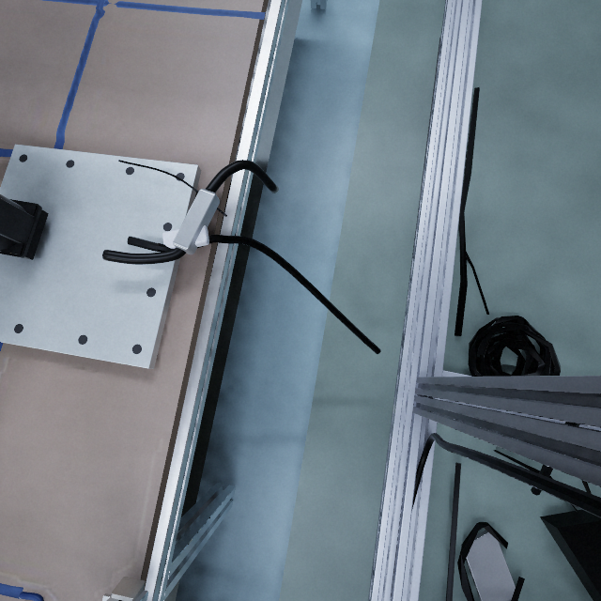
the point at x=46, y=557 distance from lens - 40.6 centimetres
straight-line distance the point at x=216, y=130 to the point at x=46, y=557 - 52.0 centimetres
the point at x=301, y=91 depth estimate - 95.5 centimetres
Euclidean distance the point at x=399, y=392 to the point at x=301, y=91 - 75.1 centimetres
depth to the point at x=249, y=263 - 87.6 centimetres
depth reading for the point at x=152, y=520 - 40.7 centimetres
